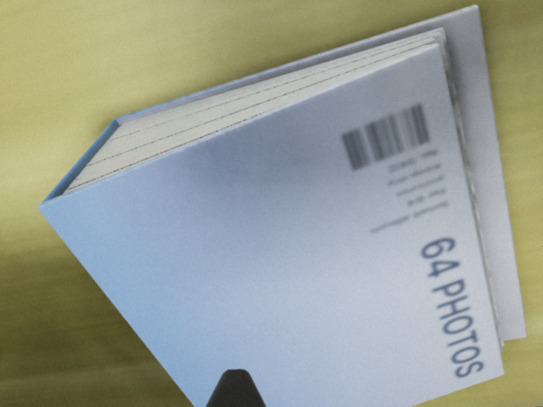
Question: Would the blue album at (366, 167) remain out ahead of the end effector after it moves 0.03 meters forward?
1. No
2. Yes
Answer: 2. Yes

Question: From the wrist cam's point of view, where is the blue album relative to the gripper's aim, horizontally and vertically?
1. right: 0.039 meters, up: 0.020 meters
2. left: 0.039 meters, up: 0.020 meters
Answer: 1. right: 0.039 meters, up: 0.020 meters

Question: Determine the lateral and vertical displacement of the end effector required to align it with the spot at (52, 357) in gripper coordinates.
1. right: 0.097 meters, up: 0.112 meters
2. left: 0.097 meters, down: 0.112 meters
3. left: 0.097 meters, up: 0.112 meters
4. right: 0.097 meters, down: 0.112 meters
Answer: 2. left: 0.097 meters, down: 0.112 meters

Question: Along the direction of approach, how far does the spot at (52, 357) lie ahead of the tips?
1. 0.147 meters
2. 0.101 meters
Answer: 1. 0.147 meters

